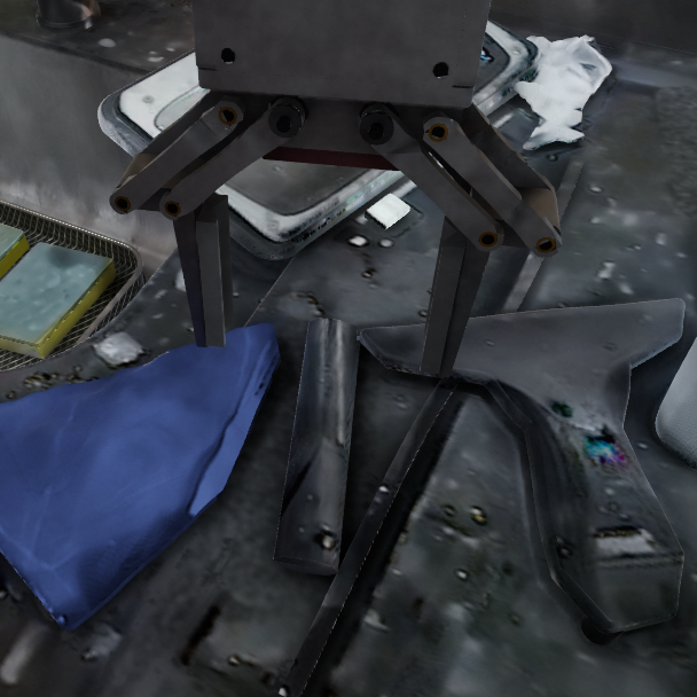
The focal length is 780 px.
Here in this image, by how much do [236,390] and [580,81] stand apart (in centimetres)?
33.5

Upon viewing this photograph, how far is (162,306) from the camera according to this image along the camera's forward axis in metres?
0.450

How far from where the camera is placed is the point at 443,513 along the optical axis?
13.78 inches

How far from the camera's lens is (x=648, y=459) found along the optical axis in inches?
14.73

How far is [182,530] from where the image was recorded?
33.3 cm

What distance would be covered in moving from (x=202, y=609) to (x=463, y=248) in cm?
17.9

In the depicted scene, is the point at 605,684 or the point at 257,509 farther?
the point at 257,509

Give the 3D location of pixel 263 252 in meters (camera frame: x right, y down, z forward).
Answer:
(-0.050, -0.054, 0.445)

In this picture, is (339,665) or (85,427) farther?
(85,427)

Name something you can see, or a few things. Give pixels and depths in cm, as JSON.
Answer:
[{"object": "blue cloth", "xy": [37, 482], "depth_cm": 34.0}, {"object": "black tube", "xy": [329, 338], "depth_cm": 39.3}, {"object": "dark grey squeegee", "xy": [597, 491], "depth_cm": 34.4}]

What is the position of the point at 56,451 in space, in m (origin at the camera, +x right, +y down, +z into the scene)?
(-0.138, 0.048, 0.352)

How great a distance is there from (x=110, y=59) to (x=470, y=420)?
431 mm

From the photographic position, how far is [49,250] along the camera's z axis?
0.695 metres

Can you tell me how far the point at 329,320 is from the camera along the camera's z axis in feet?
1.316

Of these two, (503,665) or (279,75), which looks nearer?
(279,75)

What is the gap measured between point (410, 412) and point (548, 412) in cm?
6.3

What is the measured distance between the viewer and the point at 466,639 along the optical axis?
314mm

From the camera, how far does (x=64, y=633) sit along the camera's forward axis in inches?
11.95
